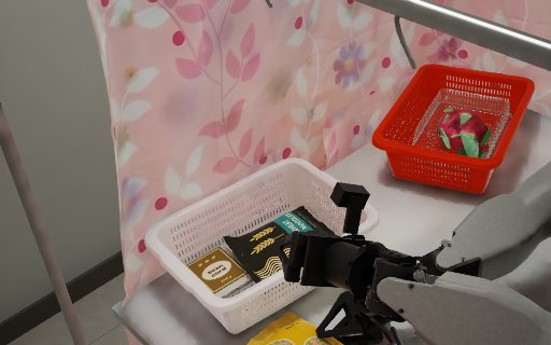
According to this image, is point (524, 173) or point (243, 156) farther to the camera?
point (524, 173)

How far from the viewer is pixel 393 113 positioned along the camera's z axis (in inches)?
61.72

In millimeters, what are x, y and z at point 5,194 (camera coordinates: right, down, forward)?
(-747, 61, 2077)

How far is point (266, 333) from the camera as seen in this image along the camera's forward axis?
4.055 ft

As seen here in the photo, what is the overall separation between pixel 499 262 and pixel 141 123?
2.028 ft

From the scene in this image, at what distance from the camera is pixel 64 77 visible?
2052mm

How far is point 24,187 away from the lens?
1.195m

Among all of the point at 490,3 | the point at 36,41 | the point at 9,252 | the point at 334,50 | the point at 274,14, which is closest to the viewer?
the point at 274,14

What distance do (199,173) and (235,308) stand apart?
28.6cm

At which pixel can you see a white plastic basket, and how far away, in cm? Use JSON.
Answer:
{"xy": [237, 314], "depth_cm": 122.1}

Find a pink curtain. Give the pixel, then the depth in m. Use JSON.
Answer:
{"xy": [127, 278], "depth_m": 1.323}

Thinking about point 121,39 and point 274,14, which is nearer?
point 121,39

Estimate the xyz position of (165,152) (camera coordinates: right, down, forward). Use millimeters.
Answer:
(-192, -35, 1301)

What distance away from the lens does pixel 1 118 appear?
1.120 meters

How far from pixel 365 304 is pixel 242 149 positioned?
602mm

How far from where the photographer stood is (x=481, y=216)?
1158 mm

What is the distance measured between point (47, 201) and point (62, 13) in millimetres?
552

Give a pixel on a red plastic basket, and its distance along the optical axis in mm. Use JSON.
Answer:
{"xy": [419, 84], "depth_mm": 1677}

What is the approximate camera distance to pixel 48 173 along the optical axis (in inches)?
84.43

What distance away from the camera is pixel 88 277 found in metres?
2.392
